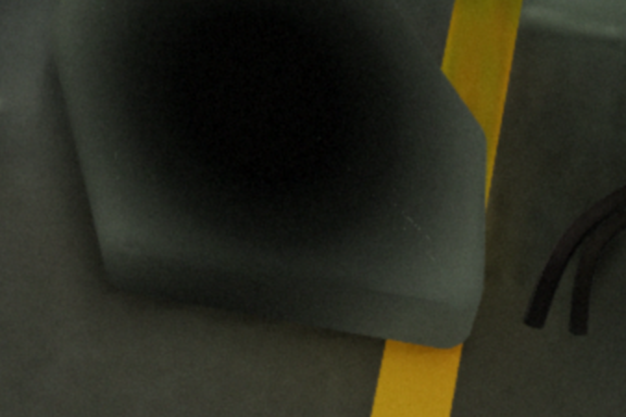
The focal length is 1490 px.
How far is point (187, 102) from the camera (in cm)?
78.2
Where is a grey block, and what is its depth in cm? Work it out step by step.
Pixel: (289, 130)
Opposite edges: (59, 75), (486, 151)
Size in pixels = √((486 - 59)² + (151 - 75)²) = 434 px
True size ≈ 22.8 cm
Distance = focal length × true size / size in pixels = 1490 × 22.8 / 434 = 78.3 cm
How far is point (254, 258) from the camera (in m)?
0.740
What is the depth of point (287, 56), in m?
0.796
